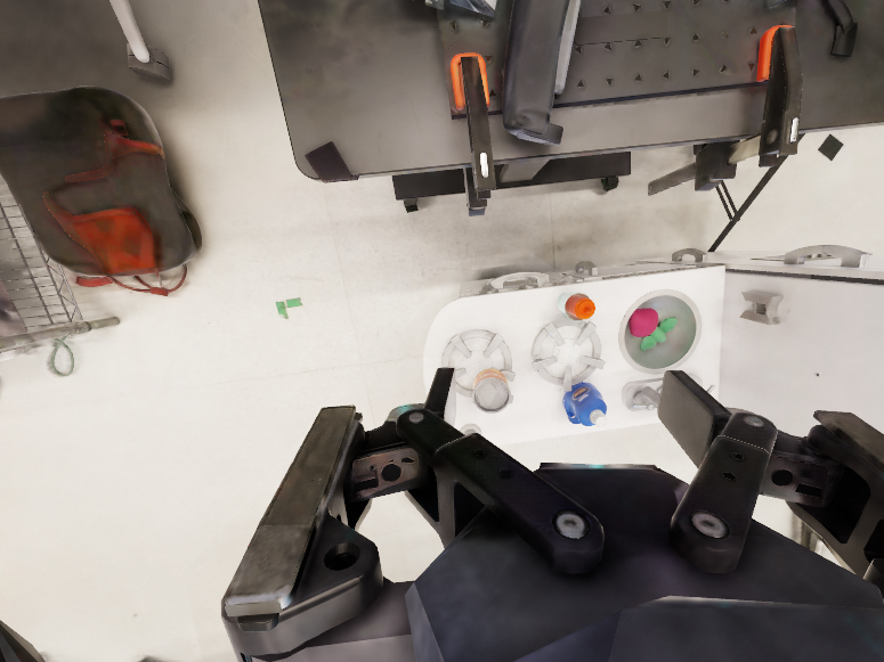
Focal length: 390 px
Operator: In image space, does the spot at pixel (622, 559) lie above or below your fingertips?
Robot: below
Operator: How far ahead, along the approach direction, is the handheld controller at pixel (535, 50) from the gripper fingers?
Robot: 205 mm
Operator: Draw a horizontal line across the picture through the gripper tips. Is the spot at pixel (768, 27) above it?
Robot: yes
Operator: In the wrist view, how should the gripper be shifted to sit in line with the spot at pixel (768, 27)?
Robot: 208 mm to the right / 209 mm up
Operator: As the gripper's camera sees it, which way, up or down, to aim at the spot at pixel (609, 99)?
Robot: up
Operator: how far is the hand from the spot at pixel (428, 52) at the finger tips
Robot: 315 mm
